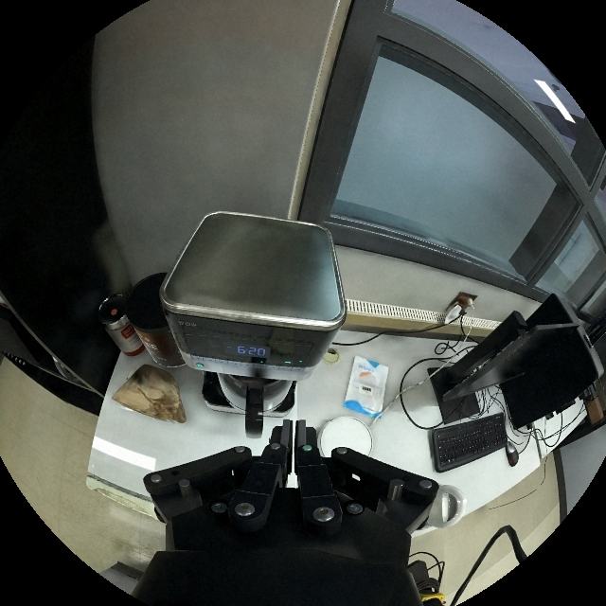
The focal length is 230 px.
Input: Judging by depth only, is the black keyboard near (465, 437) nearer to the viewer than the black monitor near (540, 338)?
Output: nope
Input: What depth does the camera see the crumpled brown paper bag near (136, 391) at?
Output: 376 millimeters
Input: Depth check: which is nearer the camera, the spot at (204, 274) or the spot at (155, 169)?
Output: the spot at (204, 274)
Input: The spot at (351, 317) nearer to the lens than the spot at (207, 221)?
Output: nope
